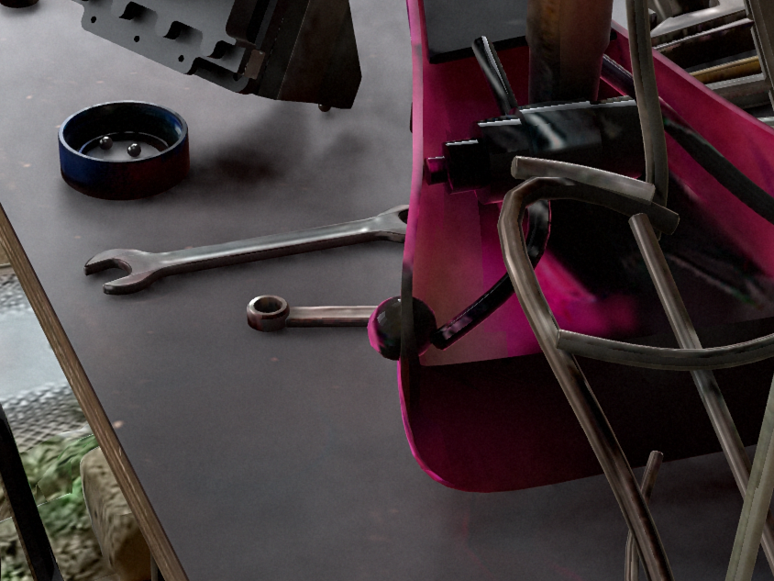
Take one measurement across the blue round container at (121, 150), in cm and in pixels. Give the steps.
Real size ≈ 4.2 cm
Opposite edges: (59, 155), (188, 145)
Apparent size = √((188 − 59)² + (155 − 145)²) = 129 px
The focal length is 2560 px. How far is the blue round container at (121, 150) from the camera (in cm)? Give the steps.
Depth = focal length × real size ÷ apparent size = 2560 × 4.2 ÷ 129 = 83.3 cm
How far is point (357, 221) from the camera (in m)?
0.832
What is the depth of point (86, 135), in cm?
86.9
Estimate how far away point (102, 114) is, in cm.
86.9
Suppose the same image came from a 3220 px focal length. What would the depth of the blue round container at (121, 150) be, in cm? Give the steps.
Depth = focal length × real size ÷ apparent size = 3220 × 4.2 ÷ 129 = 104.8 cm
